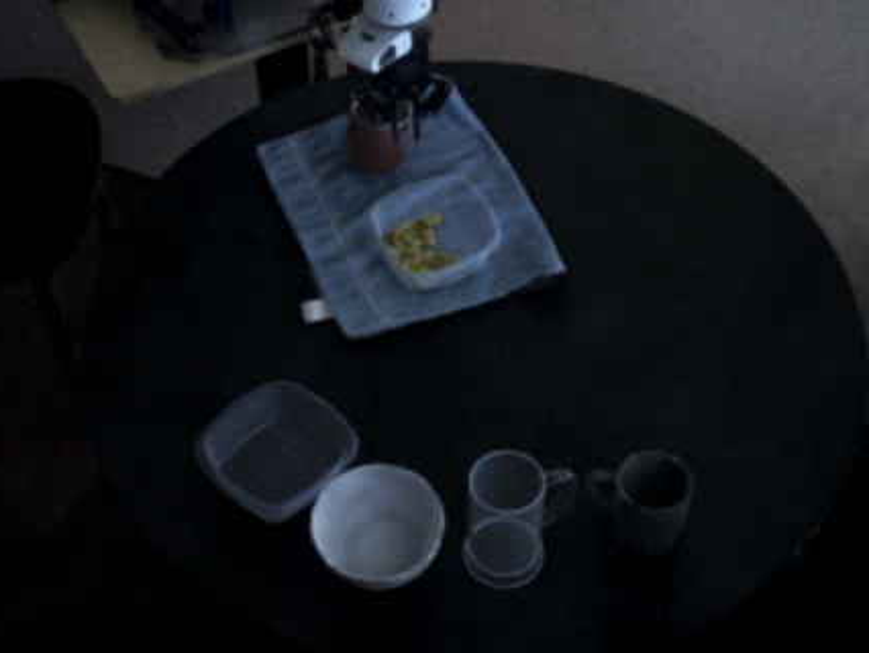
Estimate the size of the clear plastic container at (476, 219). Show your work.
Physical span ≈ 17.5 cm
Opposite edges: (379, 254), (491, 207)
Span in pixels = √((491 − 379)² + (254 − 207)²) = 121 px
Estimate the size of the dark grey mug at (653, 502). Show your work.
Physical span ≈ 11.4 cm
Opposite edges: (624, 459), (677, 539)
Span in pixels = √((677 − 624)² + (539 − 459)²) = 96 px
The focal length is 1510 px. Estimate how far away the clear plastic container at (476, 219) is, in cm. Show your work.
Distance = focal length × physical span / span in pixels = 1510 × 17.5 / 121 = 218.4 cm
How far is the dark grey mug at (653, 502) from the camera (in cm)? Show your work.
Distance = focal length × physical span / span in pixels = 1510 × 11.4 / 96 = 179.3 cm
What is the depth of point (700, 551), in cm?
182.2
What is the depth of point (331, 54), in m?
3.582
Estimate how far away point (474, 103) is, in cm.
234.8
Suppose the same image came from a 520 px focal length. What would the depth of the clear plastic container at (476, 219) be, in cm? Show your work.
Distance = focal length × physical span / span in pixels = 520 × 17.5 / 121 = 75.2 cm
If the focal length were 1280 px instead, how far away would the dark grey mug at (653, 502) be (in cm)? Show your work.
Distance = focal length × physical span / span in pixels = 1280 × 11.4 / 96 = 152.0 cm
